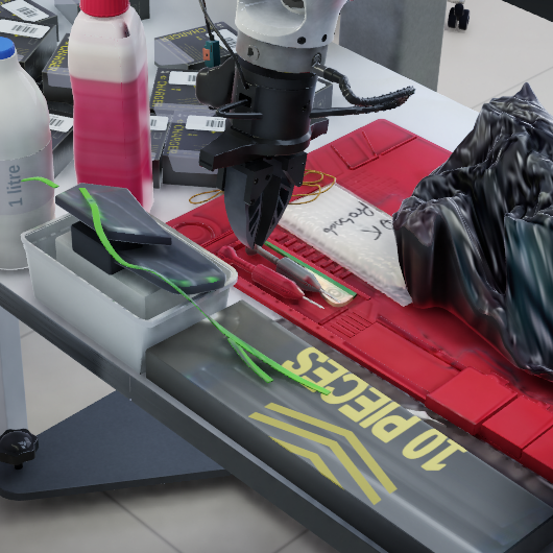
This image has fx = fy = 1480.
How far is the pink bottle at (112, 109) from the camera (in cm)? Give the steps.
Real span ≈ 7.1 cm
Endpoints: (73, 111), (149, 108)
Span in the image = sqrt((149 - 73)^2 + (111 - 108)^2) = 76 px
Distance from the camera = focal length * real span / span in the image = 1480 * 7.1 / 76 = 138.3 cm
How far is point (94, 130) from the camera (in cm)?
131.2
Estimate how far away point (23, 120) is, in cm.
123.8
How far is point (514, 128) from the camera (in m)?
1.316
